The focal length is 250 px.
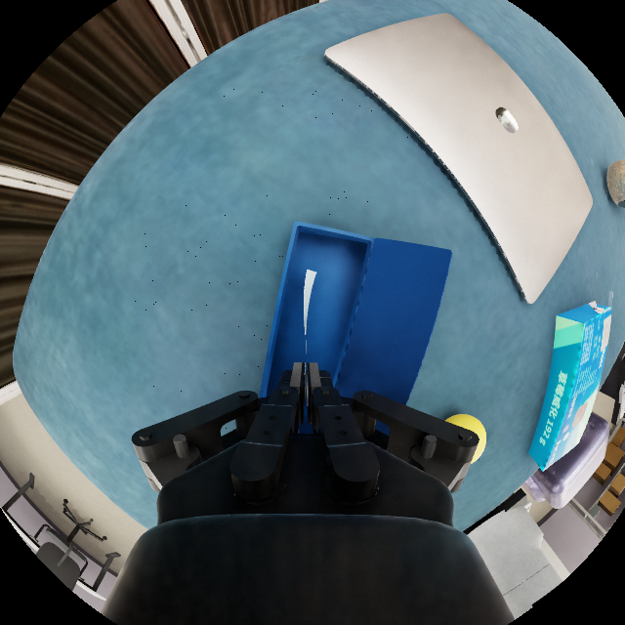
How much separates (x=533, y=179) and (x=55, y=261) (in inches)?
19.61

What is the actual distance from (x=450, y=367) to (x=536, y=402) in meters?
0.171

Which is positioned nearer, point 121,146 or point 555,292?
point 121,146

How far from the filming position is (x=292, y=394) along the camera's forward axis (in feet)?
0.362

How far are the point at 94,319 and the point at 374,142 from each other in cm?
29.4

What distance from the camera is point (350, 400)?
4.48 inches

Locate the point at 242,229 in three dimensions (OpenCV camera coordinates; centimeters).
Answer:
(-5.1, -6.1, 17.3)

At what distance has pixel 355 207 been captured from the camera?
0.567ft

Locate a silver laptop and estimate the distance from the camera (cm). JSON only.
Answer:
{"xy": [501, 117], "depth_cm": 14.4}

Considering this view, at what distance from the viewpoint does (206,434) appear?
83 mm

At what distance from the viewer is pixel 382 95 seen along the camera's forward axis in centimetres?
14.6

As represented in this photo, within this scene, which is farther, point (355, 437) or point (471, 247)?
point (471, 247)

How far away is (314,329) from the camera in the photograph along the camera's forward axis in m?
0.185

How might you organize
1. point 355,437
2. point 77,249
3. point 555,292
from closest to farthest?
point 355,437
point 77,249
point 555,292

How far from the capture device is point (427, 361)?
19.6 centimetres

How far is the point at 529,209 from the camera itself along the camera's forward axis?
0.533ft

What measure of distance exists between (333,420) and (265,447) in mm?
28

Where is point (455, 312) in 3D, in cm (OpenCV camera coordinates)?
(12.0, 0.0, 18.9)
